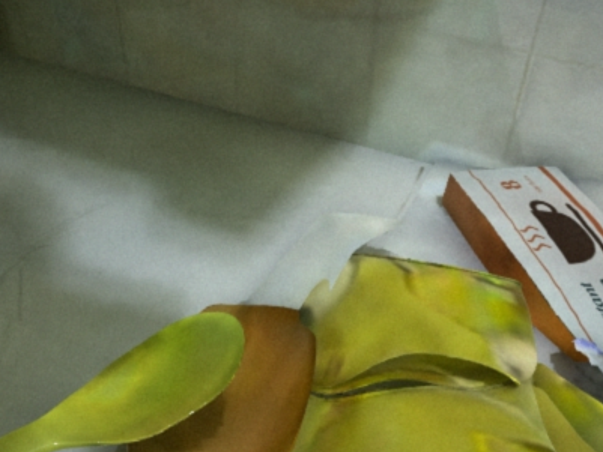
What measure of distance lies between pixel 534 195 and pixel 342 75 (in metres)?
0.17

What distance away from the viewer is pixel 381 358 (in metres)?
0.23

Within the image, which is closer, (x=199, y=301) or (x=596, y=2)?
(x=199, y=301)

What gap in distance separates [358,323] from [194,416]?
0.08 meters

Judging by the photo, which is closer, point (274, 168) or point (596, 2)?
point (596, 2)

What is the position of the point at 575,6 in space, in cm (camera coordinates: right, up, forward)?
(16.5, 13.2, 34.8)

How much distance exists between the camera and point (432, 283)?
0.28 metres

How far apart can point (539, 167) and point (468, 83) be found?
0.07m

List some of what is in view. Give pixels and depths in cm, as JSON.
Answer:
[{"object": "yellow green plastic spoon", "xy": [196, 379], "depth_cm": 17.1}, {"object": "white paper towel", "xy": [319, 263], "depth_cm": 29.9}, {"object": "white coffee packet", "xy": [585, 278], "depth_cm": 30.6}]

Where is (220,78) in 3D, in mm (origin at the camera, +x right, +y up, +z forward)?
(-64, 118, 491)

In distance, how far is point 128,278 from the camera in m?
0.32

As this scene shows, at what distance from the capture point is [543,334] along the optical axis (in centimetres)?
29.5

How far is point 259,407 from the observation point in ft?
0.79

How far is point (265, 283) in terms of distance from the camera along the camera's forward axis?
310mm

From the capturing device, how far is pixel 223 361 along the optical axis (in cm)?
17.2

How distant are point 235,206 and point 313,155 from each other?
0.295ft

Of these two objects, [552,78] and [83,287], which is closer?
[83,287]

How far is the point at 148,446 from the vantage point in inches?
8.71
